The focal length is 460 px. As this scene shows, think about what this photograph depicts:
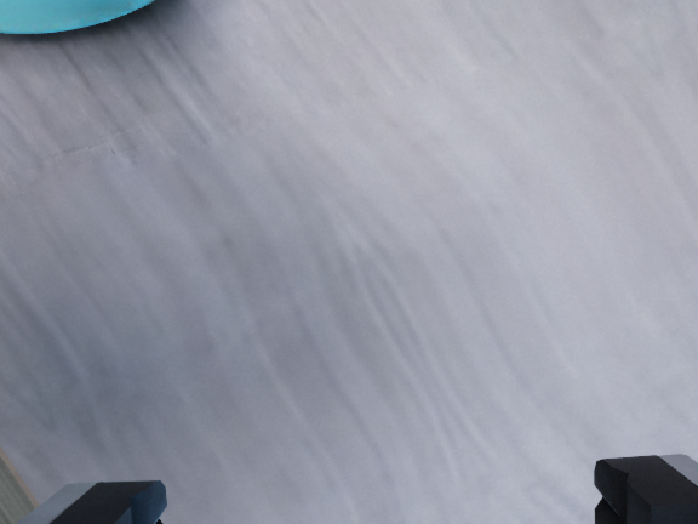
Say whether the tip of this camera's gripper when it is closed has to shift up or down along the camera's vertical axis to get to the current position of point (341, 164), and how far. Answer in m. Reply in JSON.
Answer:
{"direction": "up", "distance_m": 0.090}

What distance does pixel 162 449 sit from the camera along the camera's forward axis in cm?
23.9

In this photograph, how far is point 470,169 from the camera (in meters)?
0.219

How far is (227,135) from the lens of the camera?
227mm

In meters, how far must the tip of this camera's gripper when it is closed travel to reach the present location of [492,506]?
0.179

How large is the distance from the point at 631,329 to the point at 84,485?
0.754ft

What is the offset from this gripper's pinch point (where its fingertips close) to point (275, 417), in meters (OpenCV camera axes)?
(-0.042, 0.034, 0.151)

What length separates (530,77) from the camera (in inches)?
8.45

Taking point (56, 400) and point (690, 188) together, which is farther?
point (56, 400)

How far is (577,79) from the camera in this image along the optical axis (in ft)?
0.699

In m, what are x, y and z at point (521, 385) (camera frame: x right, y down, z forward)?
(0.086, 0.061, 0.224)

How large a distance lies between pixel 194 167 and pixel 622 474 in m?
0.212

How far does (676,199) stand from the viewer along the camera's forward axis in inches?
8.37

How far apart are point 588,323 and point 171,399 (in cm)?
20.9

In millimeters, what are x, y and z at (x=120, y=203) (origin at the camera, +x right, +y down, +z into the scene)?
(-108, -28, 233)

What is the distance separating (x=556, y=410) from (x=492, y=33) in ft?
0.614

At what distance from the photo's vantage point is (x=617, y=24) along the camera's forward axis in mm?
210

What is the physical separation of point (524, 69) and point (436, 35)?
4.5 centimetres

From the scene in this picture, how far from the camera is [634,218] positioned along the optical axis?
21.5 cm

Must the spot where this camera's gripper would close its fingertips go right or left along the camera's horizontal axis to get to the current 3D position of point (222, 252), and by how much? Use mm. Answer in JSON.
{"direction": "left", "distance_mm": 67}

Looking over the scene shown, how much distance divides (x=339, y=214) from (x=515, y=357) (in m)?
0.112

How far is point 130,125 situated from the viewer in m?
0.230

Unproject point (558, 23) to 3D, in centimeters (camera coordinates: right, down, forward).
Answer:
(10.0, -11.4, 21.2)

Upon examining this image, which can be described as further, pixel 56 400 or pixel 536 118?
pixel 56 400
